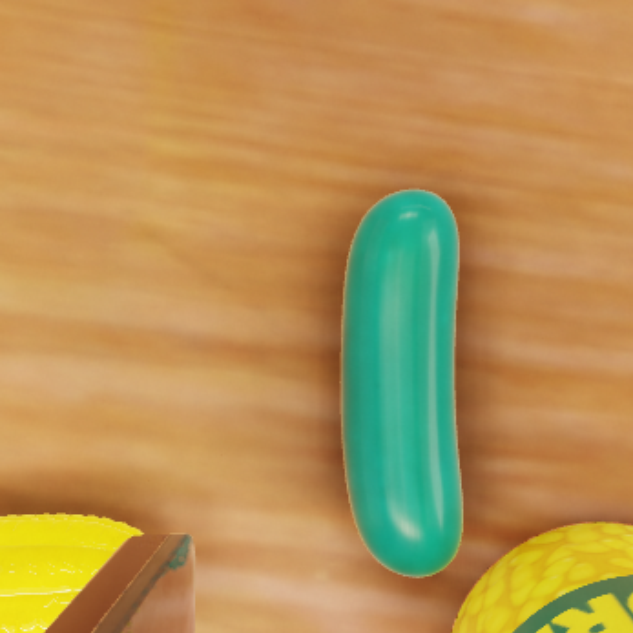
how big is the green cucumber toy at column 396, row 311 lengthwise -> I make the green cucumber toy at column 396, row 311 about 7.0 centimetres.
Find the true width of the green cucumber toy at column 396, row 311. -> 2.1 centimetres or so.
